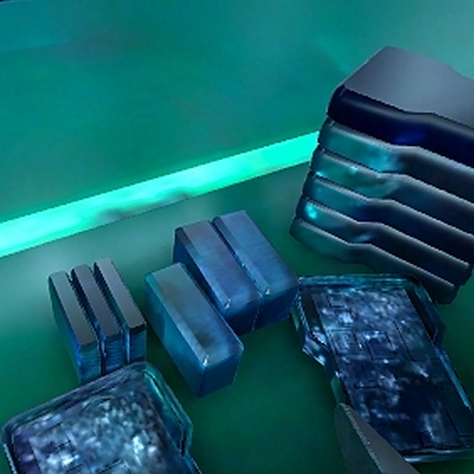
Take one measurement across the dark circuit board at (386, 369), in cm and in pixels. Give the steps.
Actual size ≈ 14.9 cm
Edge pixels: (349, 274), (424, 462)
Size in pixels = sqrt((424 - 349)^2 + (462 - 274)^2) = 202 px
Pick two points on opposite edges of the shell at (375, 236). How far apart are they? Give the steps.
Actual size ≈ 14.2 cm
Edge pixels: (296, 205), (471, 275)
Size in pixels = sqrt((471 - 296)^2 + (275 - 205)^2) = 188 px
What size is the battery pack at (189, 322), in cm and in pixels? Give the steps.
Actual size ≈ 9.4 cm
Edge pixels: (156, 269), (228, 385)
Size in pixels = sqrt((228 - 156)^2 + (385 - 269)^2) = 137 px
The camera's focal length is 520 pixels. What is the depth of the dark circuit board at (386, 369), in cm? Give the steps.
Distance = focal length * actual size / size in pixels = 520 * 14.9 / 202 = 38.4 cm
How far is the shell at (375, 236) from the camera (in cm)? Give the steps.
Distance = focal length * actual size / size in pixels = 520 * 14.2 / 188 = 39.3 cm
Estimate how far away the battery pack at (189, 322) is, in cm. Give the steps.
Distance = focal length * actual size / size in pixels = 520 * 9.4 / 137 = 35.7 cm
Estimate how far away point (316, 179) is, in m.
0.414
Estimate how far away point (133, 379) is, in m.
0.347
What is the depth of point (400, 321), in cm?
38.2
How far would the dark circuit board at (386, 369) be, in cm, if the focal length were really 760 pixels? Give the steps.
Distance = focal length * actual size / size in pixels = 760 * 14.9 / 202 = 56.1 cm
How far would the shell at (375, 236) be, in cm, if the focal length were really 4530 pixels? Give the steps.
Distance = focal length * actual size / size in pixels = 4530 * 14.2 / 188 = 342.2 cm
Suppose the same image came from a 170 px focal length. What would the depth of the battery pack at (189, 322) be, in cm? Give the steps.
Distance = focal length * actual size / size in pixels = 170 * 9.4 / 137 = 11.7 cm
